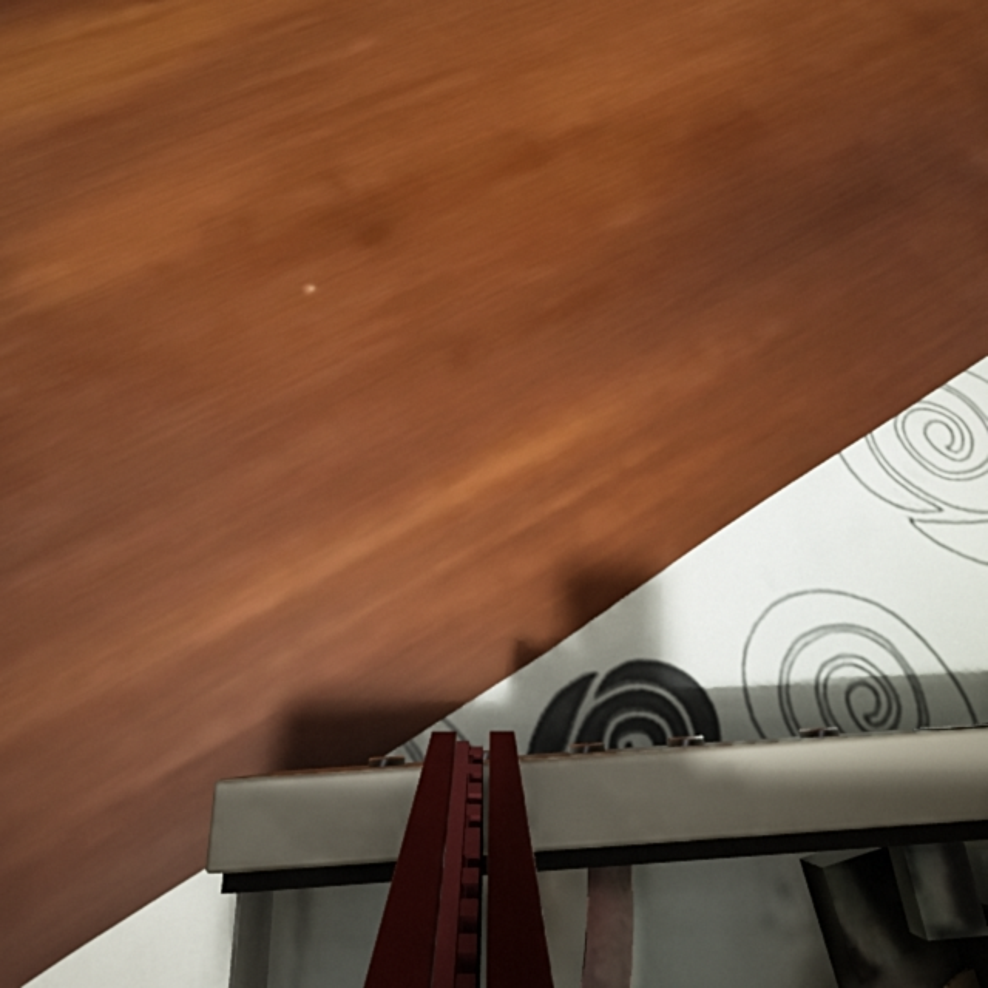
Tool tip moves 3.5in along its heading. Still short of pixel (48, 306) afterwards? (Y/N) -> Y
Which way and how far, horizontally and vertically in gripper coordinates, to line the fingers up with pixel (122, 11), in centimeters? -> The in-plane displacement from the gripper axis to pixel (122, 11) amounts to 17.2cm left and 22.8cm up.
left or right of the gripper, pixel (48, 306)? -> From the hand's current position, pixel (48, 306) is to the left.
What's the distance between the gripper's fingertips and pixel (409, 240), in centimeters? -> Pixel (409, 240) is located 19.7cm from the end effector's fingertips.
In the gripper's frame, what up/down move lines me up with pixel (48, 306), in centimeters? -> For the arm to point straight at pixel (48, 306), its up/down shift in the tool frame is 8.6cm up.
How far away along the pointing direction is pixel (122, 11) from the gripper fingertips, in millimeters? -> Pixel (122, 11) lies ahead of the gripper tips, along the gripper axis, by 243mm.
